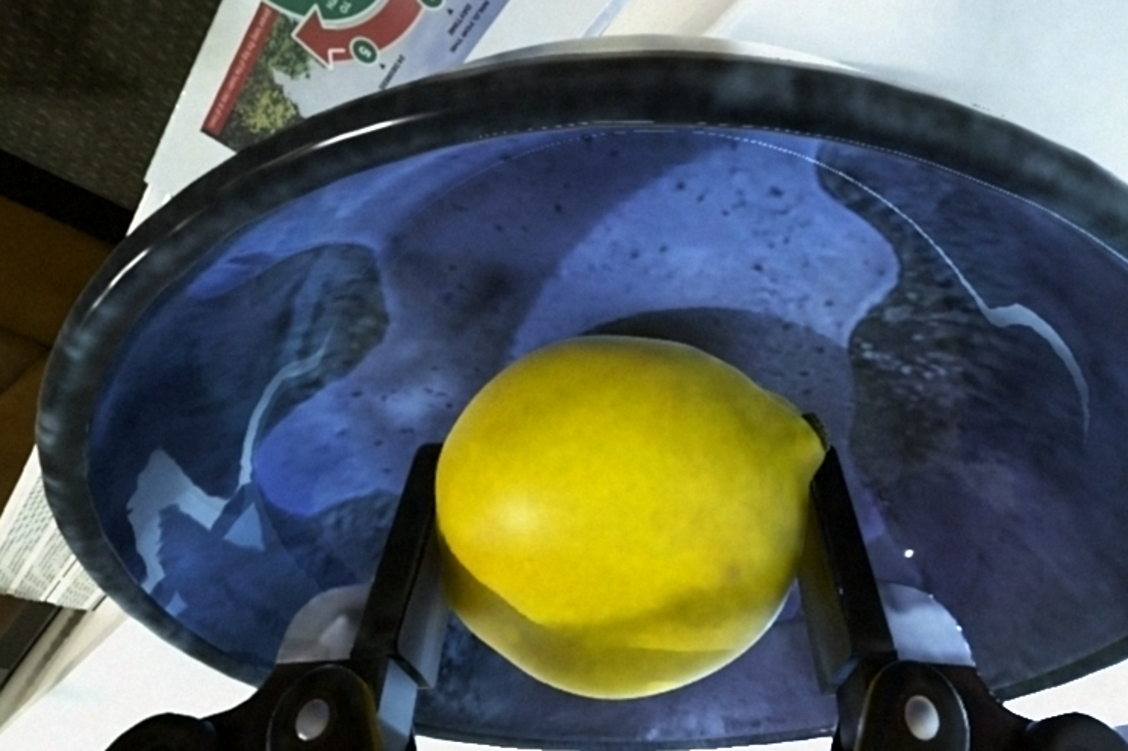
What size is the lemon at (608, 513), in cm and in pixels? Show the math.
Physical size ≈ 6.2 cm
Edge pixels: (437, 469), (799, 562)
Size in the image = √((799 − 437)² + (562 − 469)²) = 374 px
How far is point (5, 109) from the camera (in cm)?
88.3
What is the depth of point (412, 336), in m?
0.124
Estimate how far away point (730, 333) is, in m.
0.130
